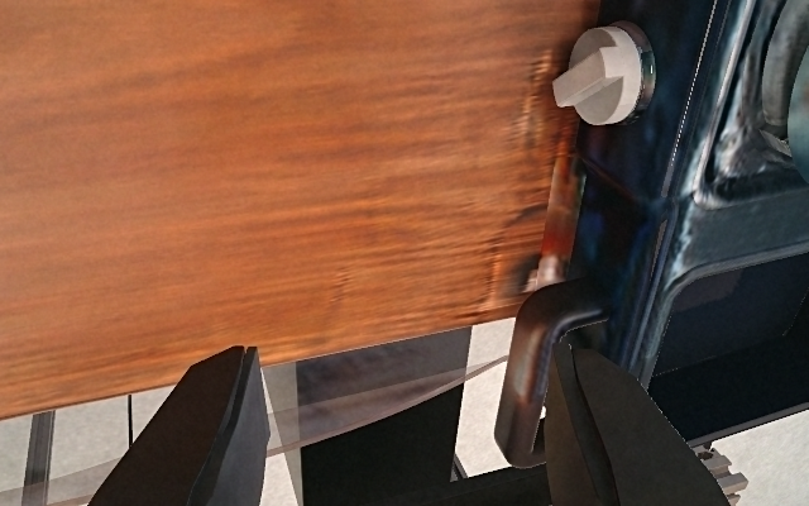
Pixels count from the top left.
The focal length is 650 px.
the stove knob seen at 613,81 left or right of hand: right
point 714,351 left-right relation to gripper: right
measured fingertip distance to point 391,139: 101 mm
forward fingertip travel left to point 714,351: 152 mm
